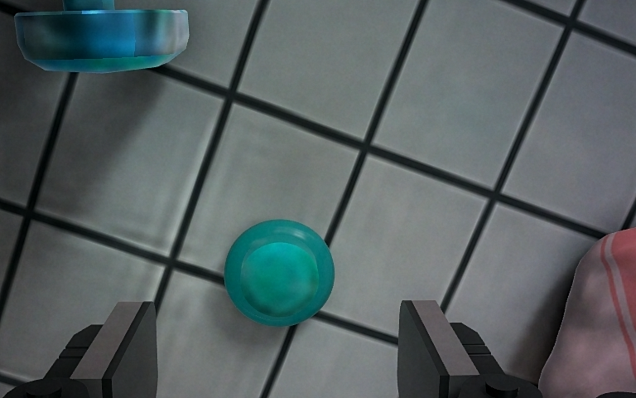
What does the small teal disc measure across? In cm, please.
2.9

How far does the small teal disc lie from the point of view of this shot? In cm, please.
18.9

